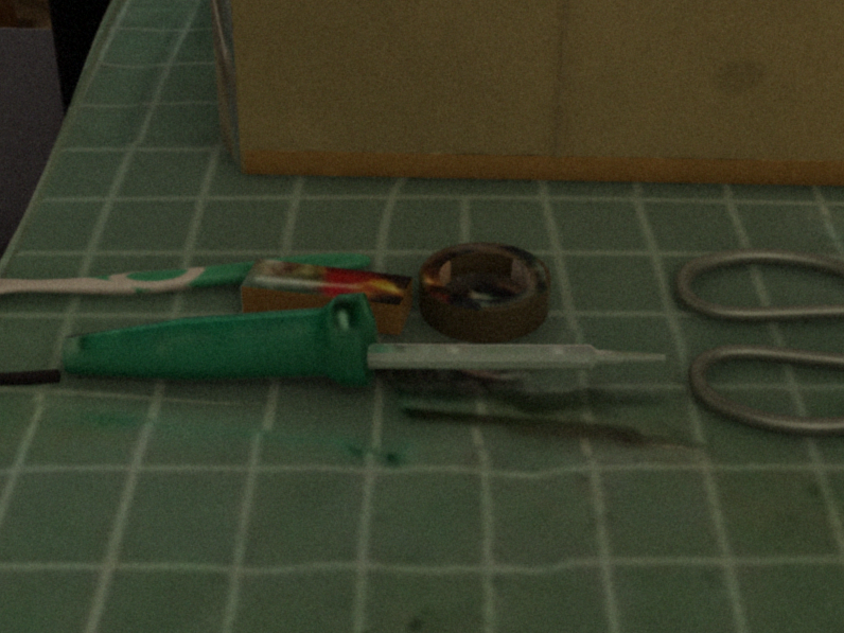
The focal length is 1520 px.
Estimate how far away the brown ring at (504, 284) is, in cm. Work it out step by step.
Actual span ≈ 5.7 cm
Opposite edges: (418, 292), (550, 292)
Apparent span = 550 − 418 = 132 px
Depth = focal length × actual span / apparent span = 1520 × 5.7 / 132 = 65.6 cm
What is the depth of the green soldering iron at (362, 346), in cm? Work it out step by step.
Actual span ≈ 3.7 cm
Opposite edges: (360, 292), (365, 386)
Apparent span = √((365 − 360)² + (386 − 292)²) = 94 px
Depth = focal length × actual span / apparent span = 1520 × 3.7 / 94 = 59.8 cm
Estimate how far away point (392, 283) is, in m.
0.656
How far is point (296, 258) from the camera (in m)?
0.683
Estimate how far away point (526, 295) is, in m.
0.650
